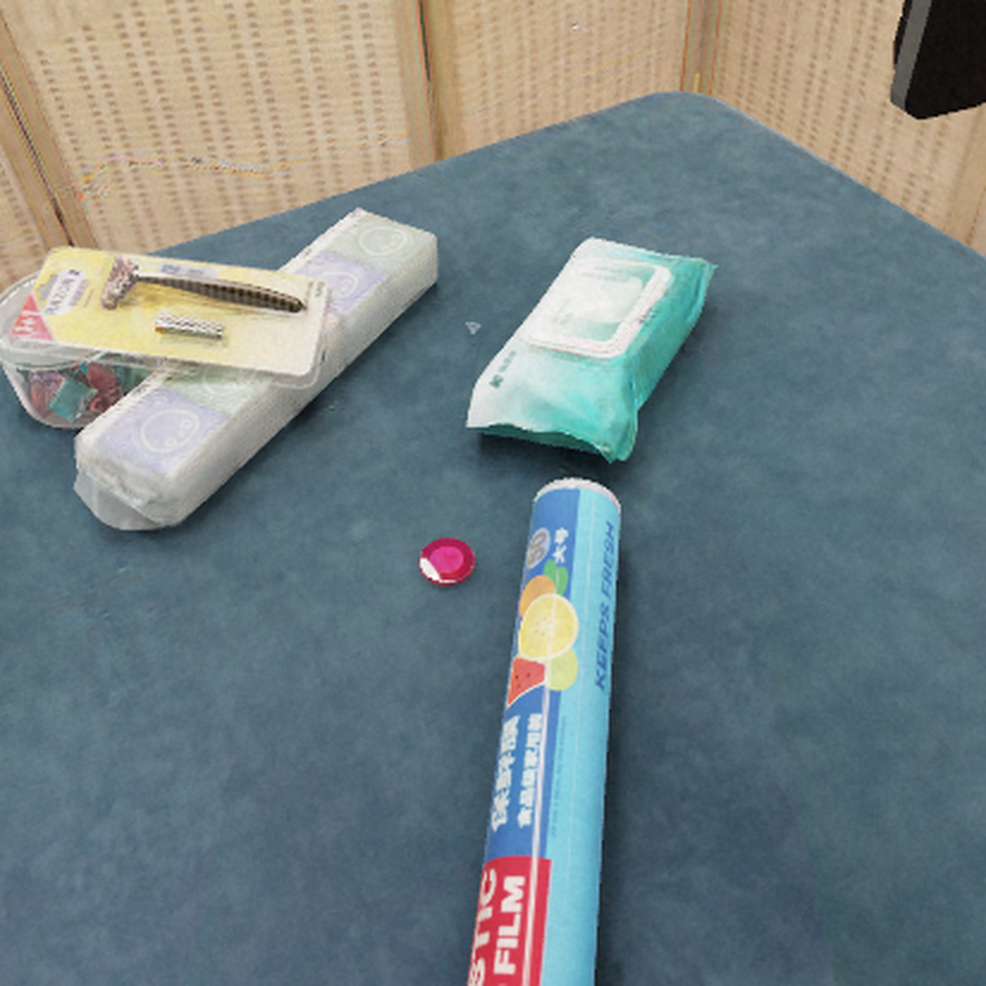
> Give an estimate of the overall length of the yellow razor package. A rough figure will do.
About 18 cm, I think.
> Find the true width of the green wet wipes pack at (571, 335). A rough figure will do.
I'd put it at 9 cm.
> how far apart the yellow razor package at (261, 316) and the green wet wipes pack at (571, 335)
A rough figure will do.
Around 20 cm, point to point.
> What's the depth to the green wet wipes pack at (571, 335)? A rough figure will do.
Approximately 56 cm.
